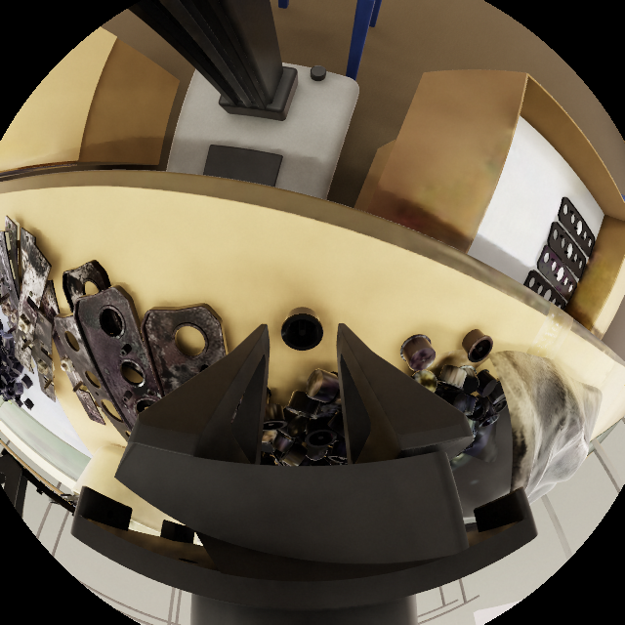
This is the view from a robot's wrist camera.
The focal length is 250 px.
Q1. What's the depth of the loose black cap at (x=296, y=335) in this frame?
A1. 0.128 m

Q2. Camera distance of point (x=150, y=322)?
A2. 0.118 m

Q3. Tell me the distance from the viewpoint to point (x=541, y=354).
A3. 0.154 m

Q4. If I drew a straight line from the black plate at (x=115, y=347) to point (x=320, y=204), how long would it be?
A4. 0.147 m

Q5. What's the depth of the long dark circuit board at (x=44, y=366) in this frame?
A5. 0.125 m

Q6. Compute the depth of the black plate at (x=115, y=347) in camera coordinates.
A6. 0.119 m

